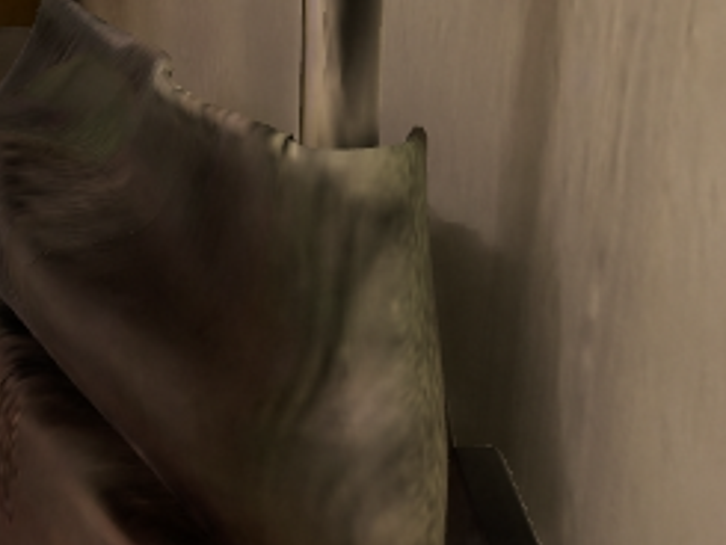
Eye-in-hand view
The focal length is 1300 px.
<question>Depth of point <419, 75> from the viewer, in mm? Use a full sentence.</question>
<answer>In camera coordinates, point <419, 75> has a depth of 435mm.</answer>
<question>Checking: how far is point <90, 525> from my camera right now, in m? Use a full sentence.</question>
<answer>The estimated depth of point <90, 525> from the camera is 0.349m.</answer>
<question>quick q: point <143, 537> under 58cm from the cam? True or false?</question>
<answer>true</answer>
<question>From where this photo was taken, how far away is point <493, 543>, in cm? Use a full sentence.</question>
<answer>Measured from the camera, point <493, 543> is 15.4cm away.</answer>
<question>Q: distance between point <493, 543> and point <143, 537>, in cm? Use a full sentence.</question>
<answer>From point <493, 543> to point <143, 537> it is 19.4cm.</answer>
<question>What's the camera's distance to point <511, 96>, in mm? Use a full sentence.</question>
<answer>Relative to the camera, point <511, 96> sits at a depth of 372mm.</answer>
